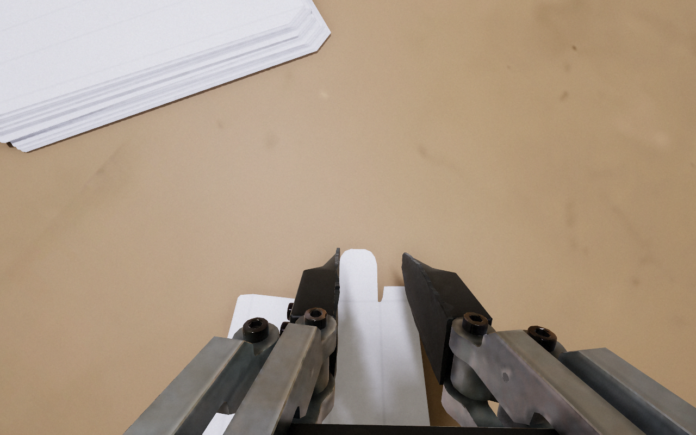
- How far is the point at (130, 37) from where the fingertips are? Report lengths in cm. A rough figure will do. Leave out the unit.
= 19
- Point the gripper at the point at (169, 154): going by the camera picture, up or down?
= up
- Relative to the hand, does the point at (169, 154) fall on the left or right?
= left
- How do I reposition the tool tip sideways and up or down so it's aimed at the point at (165, 241)? Report lengths in cm. A rough figure will do. Leave out the unit. Use signs: + is right and down.
= -11, 0
